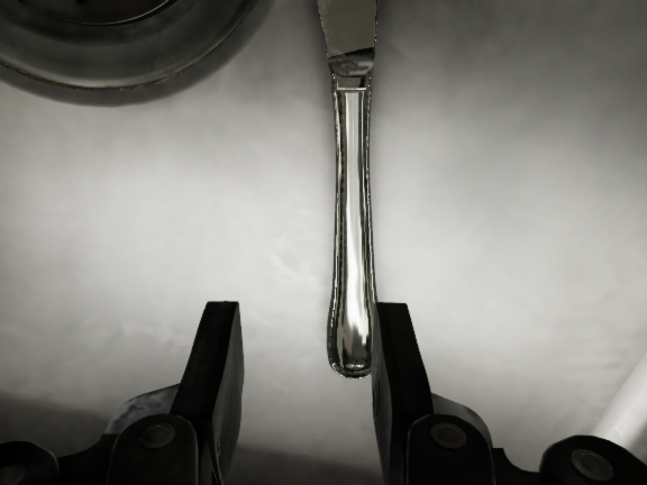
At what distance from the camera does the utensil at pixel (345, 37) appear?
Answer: Around 152 mm.
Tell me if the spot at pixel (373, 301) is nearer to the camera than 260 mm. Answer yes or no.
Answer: Yes.
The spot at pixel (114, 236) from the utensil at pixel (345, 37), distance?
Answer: That's roughly 104 mm.
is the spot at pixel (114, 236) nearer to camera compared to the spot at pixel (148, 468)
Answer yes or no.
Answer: No.
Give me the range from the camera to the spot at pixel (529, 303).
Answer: 201 mm from the camera.
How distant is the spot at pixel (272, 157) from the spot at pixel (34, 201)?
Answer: Close to 82 mm.
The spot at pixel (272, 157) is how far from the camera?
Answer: Roughly 177 mm.
